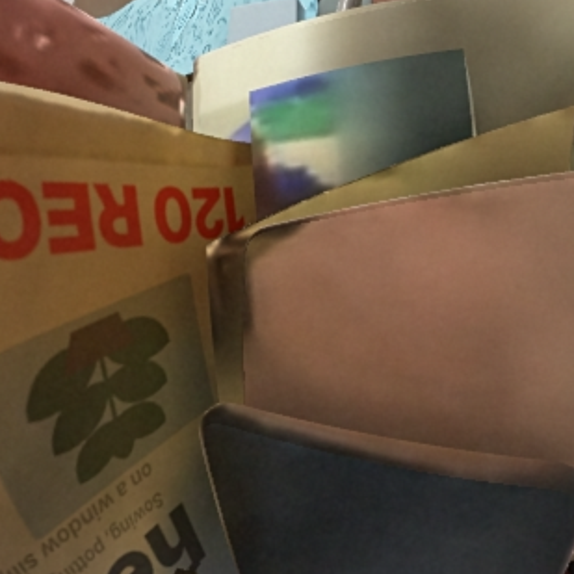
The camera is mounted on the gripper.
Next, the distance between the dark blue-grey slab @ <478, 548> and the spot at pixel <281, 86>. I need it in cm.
Just about 10.6 centimeters.

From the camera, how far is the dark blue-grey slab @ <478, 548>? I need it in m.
It's 0.048 meters away.

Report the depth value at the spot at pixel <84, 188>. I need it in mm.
69 millimeters from the camera.

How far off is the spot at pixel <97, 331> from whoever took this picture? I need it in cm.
Depth: 7.6 centimeters.

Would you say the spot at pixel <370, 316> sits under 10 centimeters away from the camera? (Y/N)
Y

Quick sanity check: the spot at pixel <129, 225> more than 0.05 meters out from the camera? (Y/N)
Y

